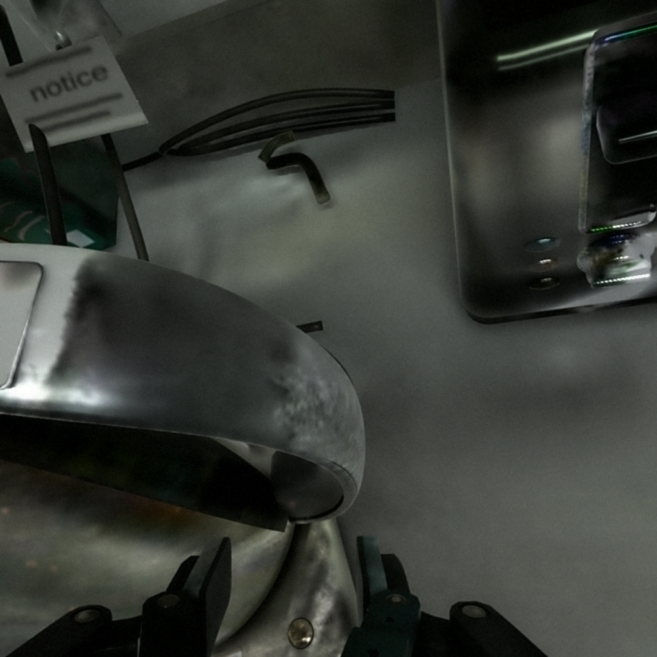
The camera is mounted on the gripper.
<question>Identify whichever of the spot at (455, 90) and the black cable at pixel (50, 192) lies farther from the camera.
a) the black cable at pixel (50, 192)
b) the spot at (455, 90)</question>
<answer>a)</answer>
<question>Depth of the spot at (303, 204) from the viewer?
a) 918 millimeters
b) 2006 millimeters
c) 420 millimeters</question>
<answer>c)</answer>
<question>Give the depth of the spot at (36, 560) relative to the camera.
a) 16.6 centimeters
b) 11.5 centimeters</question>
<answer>a)</answer>
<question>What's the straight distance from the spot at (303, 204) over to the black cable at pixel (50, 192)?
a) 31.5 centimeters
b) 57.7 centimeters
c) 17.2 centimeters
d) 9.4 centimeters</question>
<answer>c)</answer>
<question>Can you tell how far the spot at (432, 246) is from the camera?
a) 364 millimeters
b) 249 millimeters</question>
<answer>a)</answer>
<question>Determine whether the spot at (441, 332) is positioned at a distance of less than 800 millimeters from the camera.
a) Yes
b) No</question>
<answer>a)</answer>
